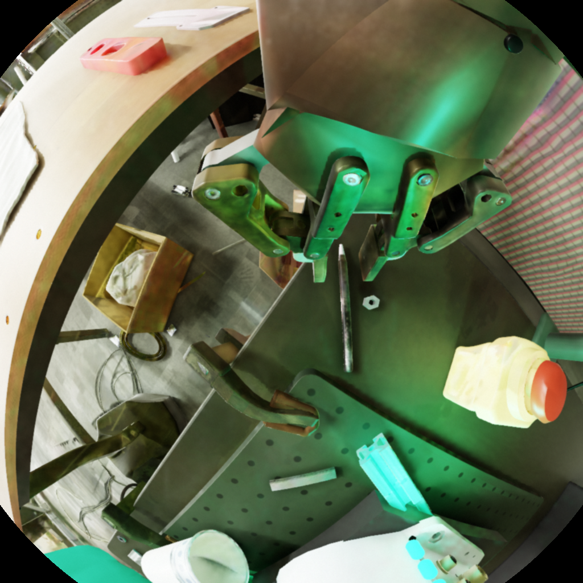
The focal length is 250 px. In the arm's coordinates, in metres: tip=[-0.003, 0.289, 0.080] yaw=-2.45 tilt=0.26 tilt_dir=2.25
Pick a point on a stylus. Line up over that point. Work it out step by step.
Stylus: at (343, 281)
Going straight down, the gripper lands at: (340, 270)
Error right in the image ≈ 0.002 m
Error up in the image ≈ -0.008 m
Image right, in the arm's axes = (cos(yaw), sin(yaw)) = (cos(-2.45), sin(-2.45)) = (-0.770, -0.638)
Image up, in the arm's axes = (-sin(yaw), cos(yaw)) = (0.638, -0.770)
Move = error right · image right + error up · image up = 0.002 · (-0.770, -0.638) + (-0.008) · (0.638, -0.770) = (-0.007, 0.005) m
Target = tip + move = (-0.003, 0.289) + (-0.007, 0.005) = (-0.010, 0.294) m
Length of the move = √((-0.007)² + 0.005²) = 0.009 m
Lined up to begin with (within 0.02 m)? 0.009 < 0.02, so yes
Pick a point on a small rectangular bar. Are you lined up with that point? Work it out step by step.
Small rectangular bar: at (306, 477)
Going straight down, the gripper lands at: (340, 270)
Error right in the image ≈ -0.031 m
Error up in the image ≈ -0.158 m
Image right, in the arm's axes = (cos(yaw), sin(yaw)) = (cos(-2.45), sin(-2.45)) = (-0.770, -0.638)
Image up, in the arm's axes = (-sin(yaw), cos(yaw)) = (0.638, -0.770)
Move = error right · image right + error up · image up = -0.031 · (-0.770, -0.638) + (-0.158) · (0.638, -0.770) = (-0.077, 0.141) m
Target = tip + move = (-0.003, 0.289) + (-0.077, 0.141) = (-0.080, 0.430) m
Length of the move = √((-0.077)² + 0.141²) = 0.161 m
Lined up (within 0.02 m)? 0.161 ≥ 0.02, so no
